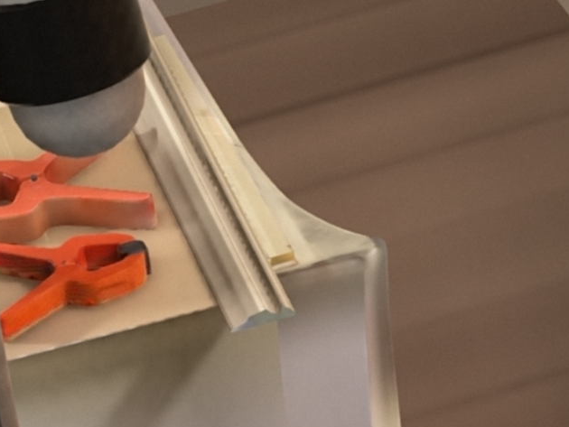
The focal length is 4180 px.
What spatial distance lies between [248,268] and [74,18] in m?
0.465

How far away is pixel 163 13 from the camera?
15.299 ft

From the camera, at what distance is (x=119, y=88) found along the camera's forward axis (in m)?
2.347

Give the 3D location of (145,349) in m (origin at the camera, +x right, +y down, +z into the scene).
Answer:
(-0.092, 0.090, 2.770)

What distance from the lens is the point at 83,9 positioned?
7.595 ft

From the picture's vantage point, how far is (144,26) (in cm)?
236.1

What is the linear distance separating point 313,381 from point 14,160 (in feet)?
0.832

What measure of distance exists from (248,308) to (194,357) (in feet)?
0.307

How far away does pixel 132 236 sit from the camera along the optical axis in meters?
2.769

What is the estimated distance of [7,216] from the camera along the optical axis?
9.184ft

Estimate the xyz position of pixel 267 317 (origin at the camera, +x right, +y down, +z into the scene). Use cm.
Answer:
(-1.1, 6.7, 270.7)

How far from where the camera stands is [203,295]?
274.2 cm

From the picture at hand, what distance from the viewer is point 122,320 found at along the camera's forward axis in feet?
8.956

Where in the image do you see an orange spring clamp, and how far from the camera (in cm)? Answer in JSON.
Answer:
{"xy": [126, 274], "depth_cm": 274.2}
